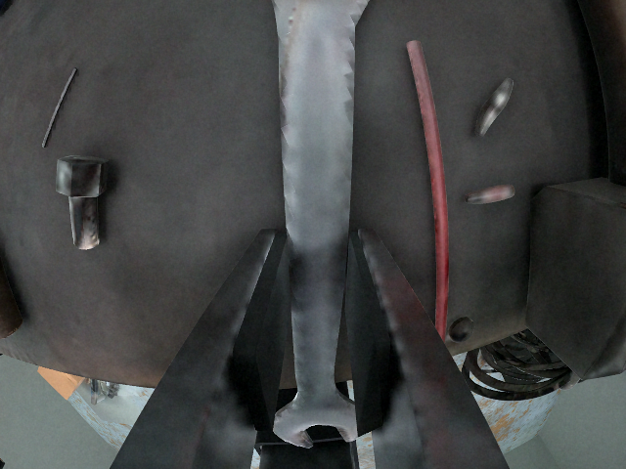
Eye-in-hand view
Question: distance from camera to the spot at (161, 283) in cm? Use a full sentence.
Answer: The spot at (161, 283) sits 7.7 cm from the camera.

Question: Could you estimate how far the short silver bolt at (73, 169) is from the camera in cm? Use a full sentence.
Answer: The short silver bolt at (73, 169) sits 5.2 cm from the camera.

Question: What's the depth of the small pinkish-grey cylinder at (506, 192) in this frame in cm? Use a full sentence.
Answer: Relative to the camera, the small pinkish-grey cylinder at (506, 192) sits at a depth of 6.5 cm.

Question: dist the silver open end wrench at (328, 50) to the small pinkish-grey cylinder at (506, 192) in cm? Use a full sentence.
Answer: The estimated distance from the small pinkish-grey cylinder at (506, 192) to the silver open end wrench at (328, 50) is 6.1 cm.

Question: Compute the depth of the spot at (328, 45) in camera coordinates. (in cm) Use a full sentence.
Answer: In camera coordinates, the spot at (328, 45) has a depth of 5.4 cm.

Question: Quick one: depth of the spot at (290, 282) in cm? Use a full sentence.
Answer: The spot at (290, 282) lies at roughly 7.2 cm from the camera.

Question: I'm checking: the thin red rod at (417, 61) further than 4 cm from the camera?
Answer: Yes

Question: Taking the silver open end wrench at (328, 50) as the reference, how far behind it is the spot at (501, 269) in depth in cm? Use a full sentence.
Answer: The front-to-back separation from the silver open end wrench at (328, 50) back to the spot at (501, 269) is 2.3 cm.

